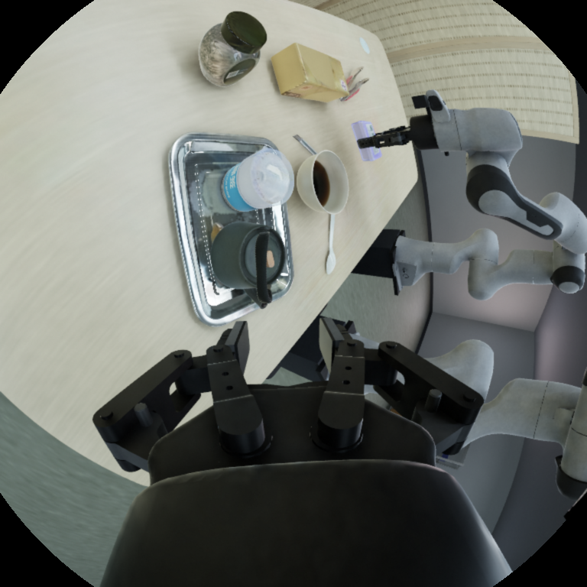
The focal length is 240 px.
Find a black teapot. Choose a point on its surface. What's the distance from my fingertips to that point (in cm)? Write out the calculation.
Where the fingertips would meet: at (284, 336), depth ≈ 15.3 cm
Black teapot: at (222, 264), depth ≈ 29.9 cm
Forward = object depth - fingertip depth = 29.9 - 15.3 = 14.6 cm
Right of the fingertips ≈ -8.5 cm
Down from the fingertips ≈ -6.4 cm
Total distance = √(forward² + right² + down²) = √(14.6² + (-8.5)² + (-6.4)²) = 18.1 cm
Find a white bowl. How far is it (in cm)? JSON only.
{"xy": [323, 186], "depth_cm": 44.2}
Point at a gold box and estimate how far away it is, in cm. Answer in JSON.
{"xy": [299, 65], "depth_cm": 28.5}
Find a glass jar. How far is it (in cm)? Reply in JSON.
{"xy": [212, 60], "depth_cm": 19.5}
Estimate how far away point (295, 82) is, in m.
0.310
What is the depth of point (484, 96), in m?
0.695
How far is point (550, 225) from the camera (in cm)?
27.4
